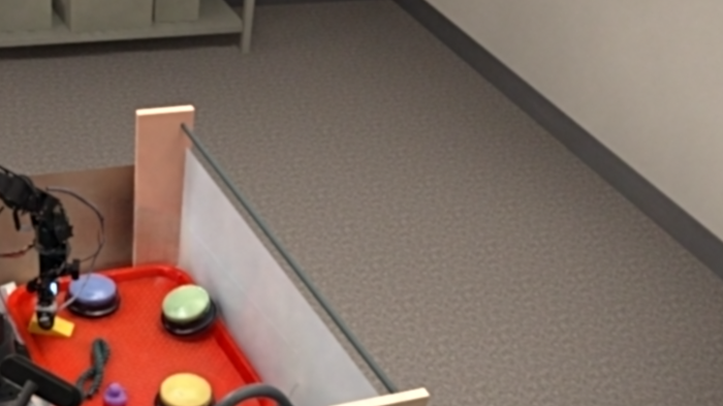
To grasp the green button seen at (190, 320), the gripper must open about 0.08 m.
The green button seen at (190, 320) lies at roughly 1.68 m from the camera.
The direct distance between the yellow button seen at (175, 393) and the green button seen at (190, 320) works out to 0.18 m.
